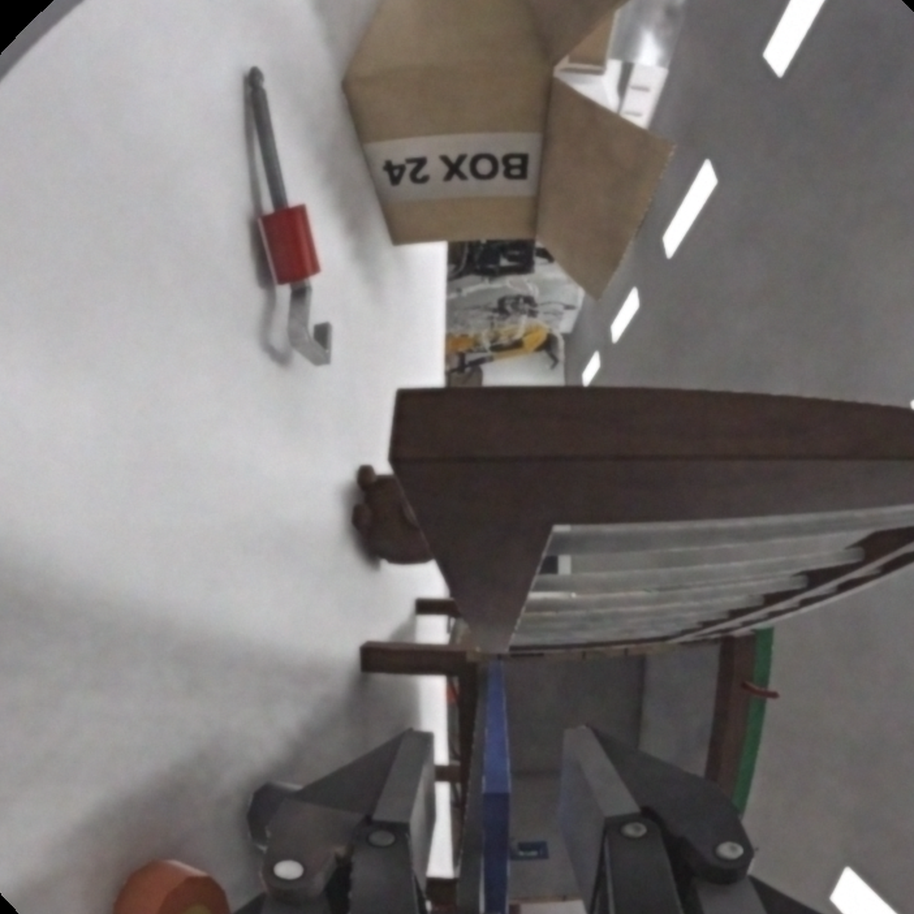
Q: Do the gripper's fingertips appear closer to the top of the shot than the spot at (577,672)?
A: no
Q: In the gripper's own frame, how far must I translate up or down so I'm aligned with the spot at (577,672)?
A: down: 6.7 cm
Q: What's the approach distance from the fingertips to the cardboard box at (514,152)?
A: 7.6 cm
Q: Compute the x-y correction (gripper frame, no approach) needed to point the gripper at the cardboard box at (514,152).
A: right: 1.6 cm and up: 26.3 cm
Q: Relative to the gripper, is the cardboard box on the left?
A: no
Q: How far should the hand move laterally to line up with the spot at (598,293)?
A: right: 7.1 cm
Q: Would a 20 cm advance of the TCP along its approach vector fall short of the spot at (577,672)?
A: yes
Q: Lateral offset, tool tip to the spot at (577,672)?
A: right: 8.5 cm
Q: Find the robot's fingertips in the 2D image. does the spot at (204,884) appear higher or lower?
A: lower
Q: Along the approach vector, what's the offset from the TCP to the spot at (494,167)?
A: 8.8 cm
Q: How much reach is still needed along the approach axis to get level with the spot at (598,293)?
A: 14.1 cm
